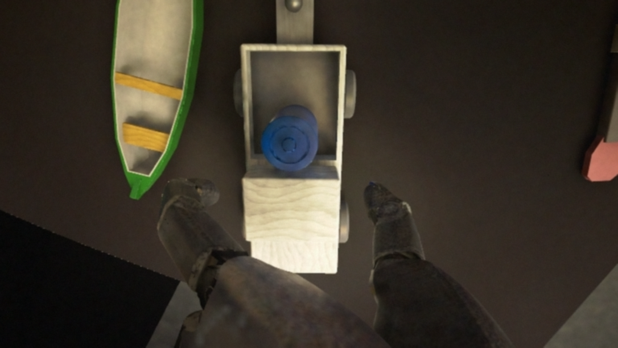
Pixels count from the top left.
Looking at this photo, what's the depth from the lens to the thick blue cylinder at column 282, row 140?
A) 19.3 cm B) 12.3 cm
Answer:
A
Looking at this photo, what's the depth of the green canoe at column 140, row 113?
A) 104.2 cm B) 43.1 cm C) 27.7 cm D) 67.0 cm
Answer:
C
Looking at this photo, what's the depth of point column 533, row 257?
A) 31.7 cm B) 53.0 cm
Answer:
A
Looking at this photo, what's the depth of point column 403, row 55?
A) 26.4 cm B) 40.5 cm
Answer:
A
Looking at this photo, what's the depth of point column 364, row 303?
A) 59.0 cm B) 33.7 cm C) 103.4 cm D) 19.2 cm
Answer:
B
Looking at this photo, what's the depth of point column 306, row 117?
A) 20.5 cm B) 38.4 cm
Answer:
A
